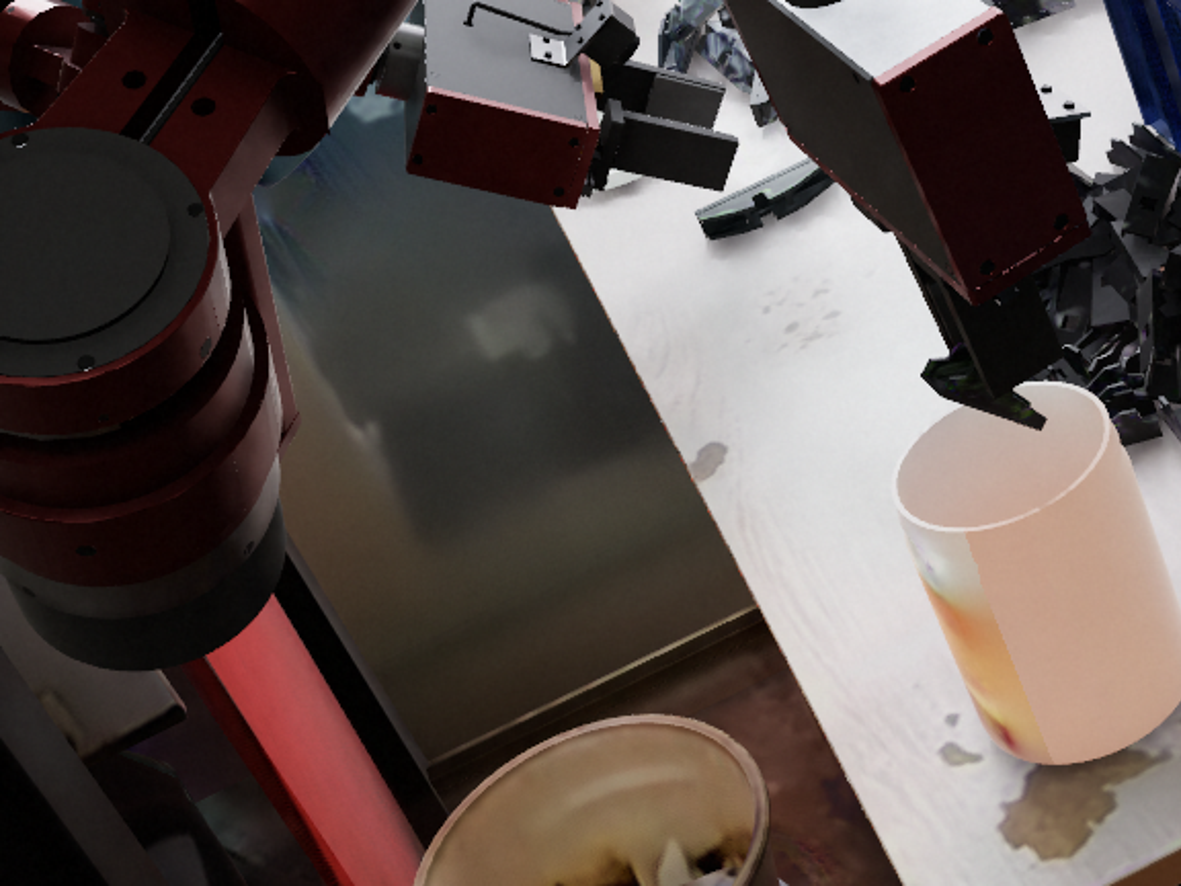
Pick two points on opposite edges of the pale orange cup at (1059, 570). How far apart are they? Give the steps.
Actual size ≈ 8.3 cm
Endpoints: (935, 614), (1156, 536)
Size in the image = sqrt((1156 - 935)^2 + (614 - 536)^2) = 234 px
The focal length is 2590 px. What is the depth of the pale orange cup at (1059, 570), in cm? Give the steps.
Distance = focal length * actual size / size in the image = 2590 * 8.3 / 234 = 91.9 cm
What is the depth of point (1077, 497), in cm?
88.1
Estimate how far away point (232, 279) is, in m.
0.648
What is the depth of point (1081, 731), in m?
0.929
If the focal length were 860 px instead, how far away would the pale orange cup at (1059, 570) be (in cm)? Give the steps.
Distance = focal length * actual size / size in the image = 860 * 8.3 / 234 = 30.5 cm
